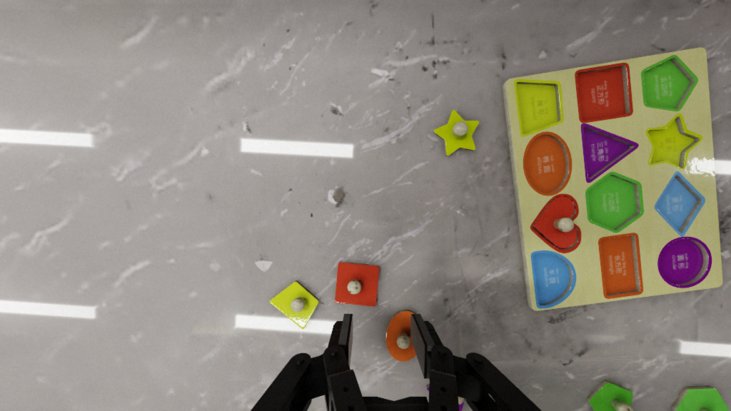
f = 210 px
Quick check: how far is the surface at (300, 362) from the puzzle board seen at (630, 172) (cm)? Leave out the unit.
31.7
Quick check: how far is the surface at (61, 37) from the surface at (475, 376) (cm)? Leave out the unit.
45.2
Quick check: how far is the surface at (380, 1) from the surface at (111, 311) (cm)? Leave out the unit.
41.5
Quick check: how far is the surface at (58, 336) from the surface at (519, 185) (cm)? Leave out the unit.
49.9
In this image, which is closer: the puzzle board seen at (630, 172) or the surface at (475, 376)?
surface at (475, 376)
In this picture, how far from the camera is the surface at (58, 336) (cm)? Leave out the unit.
22.5
I want the depth gap: how far behind the surface at (300, 362) is the surface at (519, 185) (cm)? Leave out the unit.
8.5
Let me know the depth of the surface at (380, 1). (in cm) Leave out the unit.
20.1
